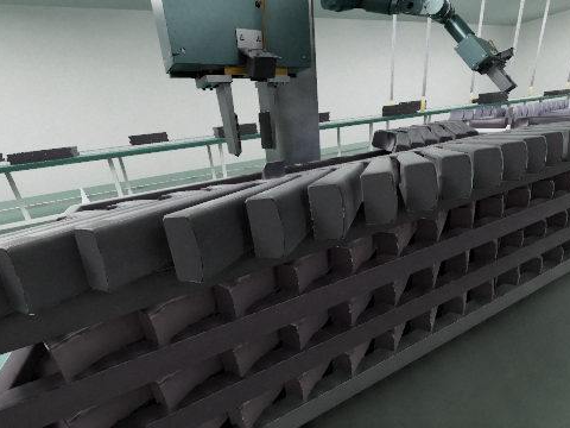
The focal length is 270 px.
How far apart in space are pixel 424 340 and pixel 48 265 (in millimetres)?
206

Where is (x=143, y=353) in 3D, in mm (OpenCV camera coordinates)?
(-58, 57, 107)

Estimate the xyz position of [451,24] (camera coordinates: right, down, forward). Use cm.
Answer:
(47.8, -54.2, 77.3)

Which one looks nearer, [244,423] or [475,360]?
[244,423]

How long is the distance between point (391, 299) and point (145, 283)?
0.451 feet

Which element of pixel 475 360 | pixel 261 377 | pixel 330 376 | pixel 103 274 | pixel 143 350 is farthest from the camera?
pixel 475 360

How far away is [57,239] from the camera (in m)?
0.08

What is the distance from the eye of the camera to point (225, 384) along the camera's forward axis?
0.13 metres

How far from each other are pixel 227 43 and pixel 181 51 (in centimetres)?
4.5

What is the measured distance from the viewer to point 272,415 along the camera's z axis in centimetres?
14.2

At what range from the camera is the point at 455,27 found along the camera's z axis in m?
0.77

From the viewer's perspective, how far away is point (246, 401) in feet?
0.43

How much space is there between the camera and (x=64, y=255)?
85 millimetres

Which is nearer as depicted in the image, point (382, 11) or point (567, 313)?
point (567, 313)

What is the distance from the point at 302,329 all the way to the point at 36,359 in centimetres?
12.1

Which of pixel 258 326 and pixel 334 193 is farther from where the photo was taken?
pixel 258 326

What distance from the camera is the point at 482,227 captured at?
18.6 cm

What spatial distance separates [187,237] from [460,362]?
0.670ft

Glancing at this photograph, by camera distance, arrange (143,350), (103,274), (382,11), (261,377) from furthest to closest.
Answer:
1. (382,11)
2. (261,377)
3. (143,350)
4. (103,274)

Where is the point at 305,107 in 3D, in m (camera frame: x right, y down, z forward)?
(0.052, -0.266, 0.669)

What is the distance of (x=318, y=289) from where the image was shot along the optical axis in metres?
0.14

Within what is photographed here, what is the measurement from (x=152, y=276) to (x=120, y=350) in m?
0.04

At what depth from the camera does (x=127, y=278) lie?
9.0cm
